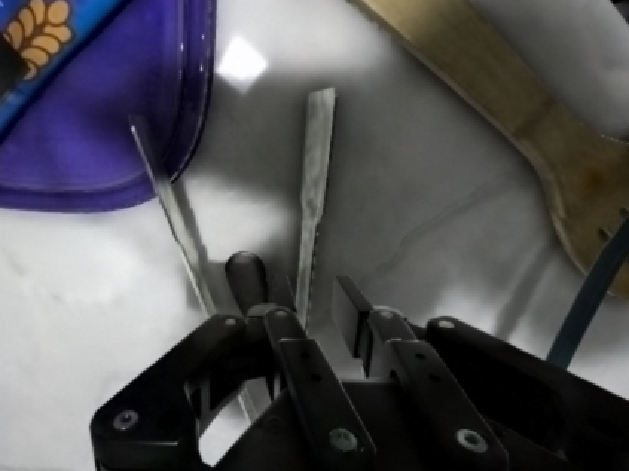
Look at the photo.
For point (235,57) versus point (534,60), closer to the camera is point (235,57).
In the depth comparison of point (247,49) and point (607,198), the closer one is point (247,49).
The estimated depth of point (260,12) from the camera is 13.9 centimeters.
Point (607,198) and point (260,12) are 18.5 centimeters apart.
The depth of point (33,272) is 15.6 centimeters.
The depth at point (281,198) is 17.0 centimeters.
